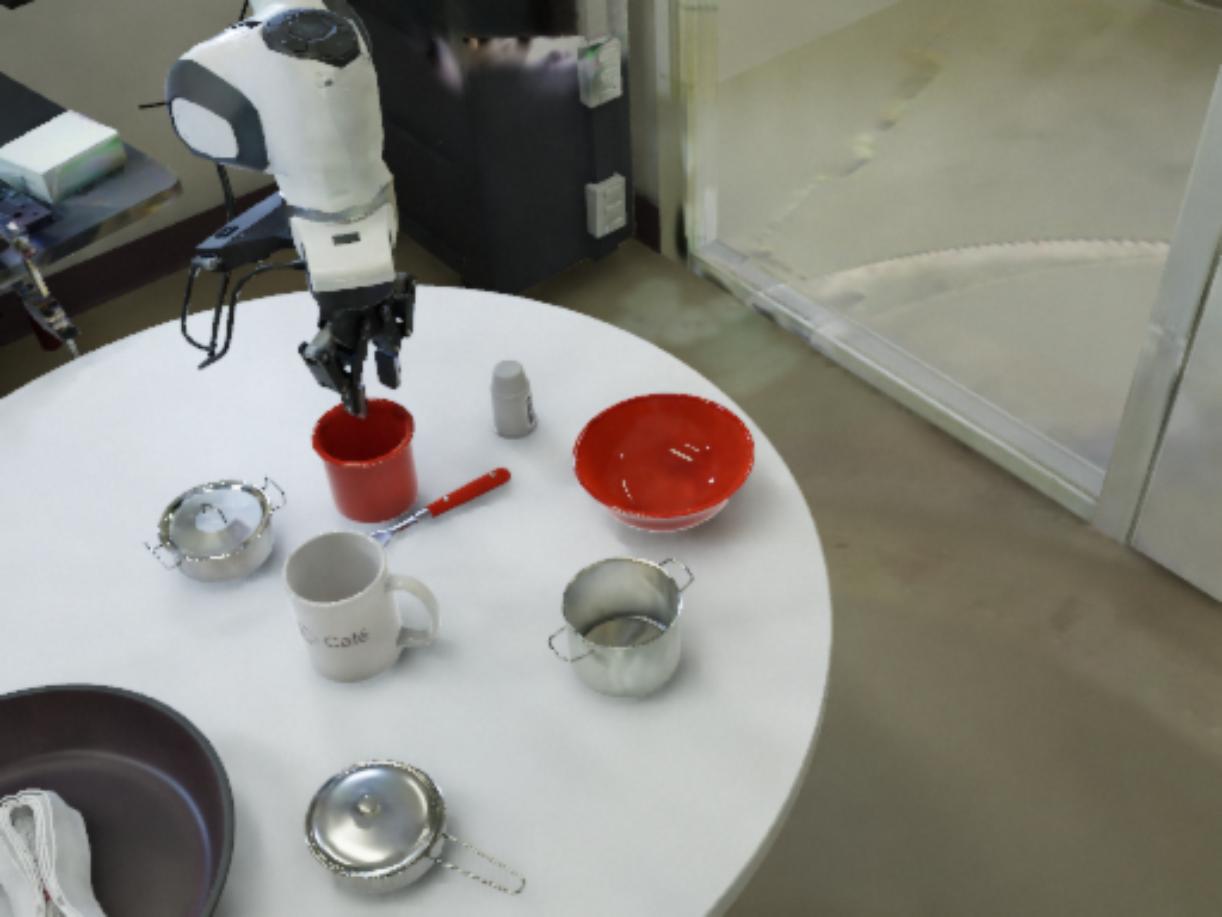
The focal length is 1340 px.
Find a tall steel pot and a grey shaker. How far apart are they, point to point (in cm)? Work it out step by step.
Tall steel pot: pixel (602, 626), depth: about 112.4 cm
Grey shaker: pixel (504, 421), depth: about 129.0 cm
Gap across the image: about 20.0 cm
Depth gap = 129.0 - 112.4 = 16.6 cm
Total distance = sqrt(gap across the image^2 + depth gap^2) = sqrt(20.0^2 + 16.6^2) = 26.0 cm
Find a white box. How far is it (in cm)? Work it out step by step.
Pixel: (65, 146)
Edge pixels: (9, 185), (112, 129)
Size in the image = sqrt((112 - 9)^2 + (185 - 129)^2) = 117 px
Actual size: about 12.6 cm
Depth = focal length * actual size / size in the image = 1340 * 12.6 / 117 = 144.3 cm
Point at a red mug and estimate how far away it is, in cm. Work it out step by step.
Pixel: (383, 471)
Edge pixels: (324, 472), (412, 450)
Size in the image = sqrt((412 - 324)^2 + (472 - 450)^2) = 91 px
Actual size: about 7.9 cm
Depth = focal length * actual size / size in the image = 1340 * 7.9 / 91 = 116.3 cm
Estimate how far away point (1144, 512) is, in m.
2.087
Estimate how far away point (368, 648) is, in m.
1.071
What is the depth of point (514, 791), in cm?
101.1
